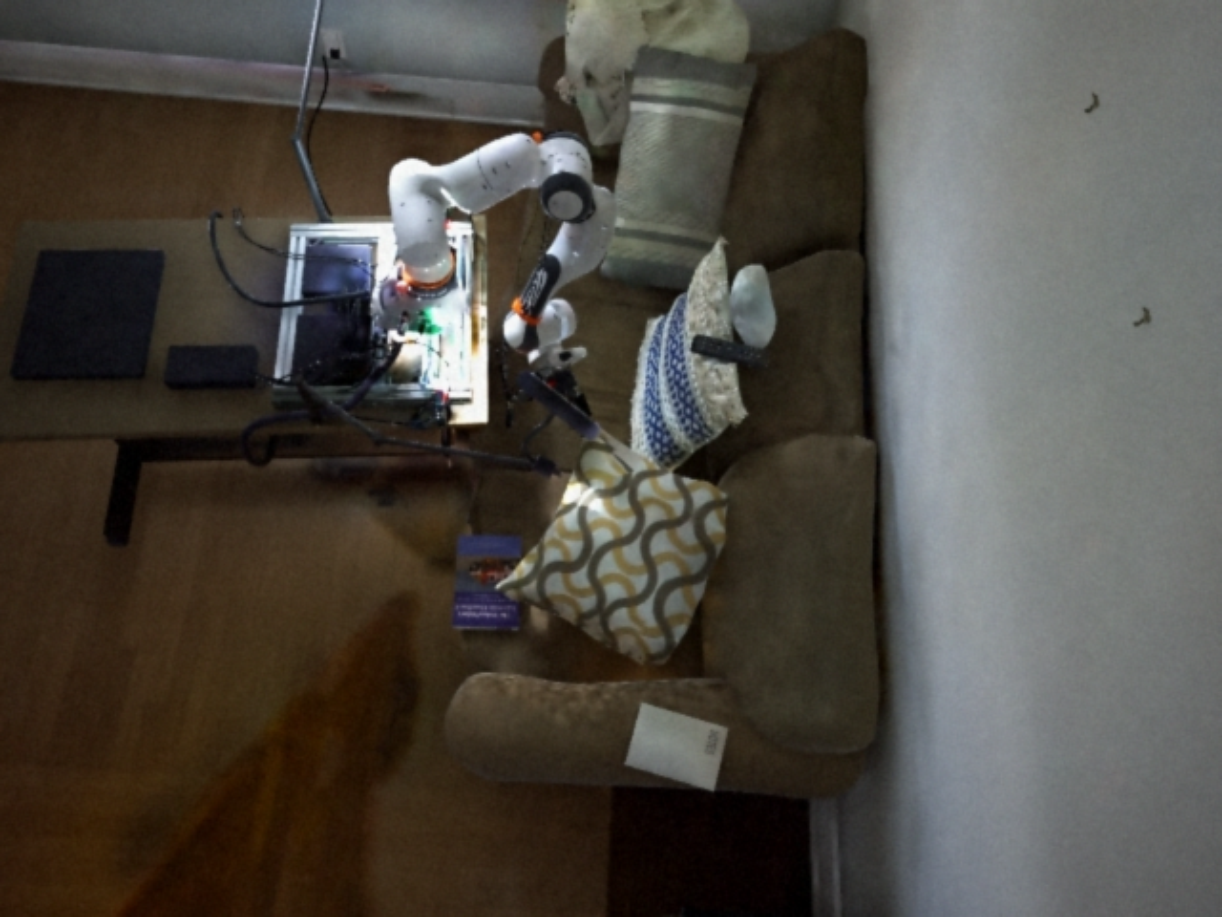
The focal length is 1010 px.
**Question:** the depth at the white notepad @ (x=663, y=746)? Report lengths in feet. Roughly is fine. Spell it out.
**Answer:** seven feet

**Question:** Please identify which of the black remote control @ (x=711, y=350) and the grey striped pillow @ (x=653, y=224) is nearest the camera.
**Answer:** the black remote control

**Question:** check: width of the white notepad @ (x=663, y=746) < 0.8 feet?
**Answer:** yes

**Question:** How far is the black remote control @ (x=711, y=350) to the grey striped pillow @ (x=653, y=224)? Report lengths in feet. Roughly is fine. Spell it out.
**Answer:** two feet

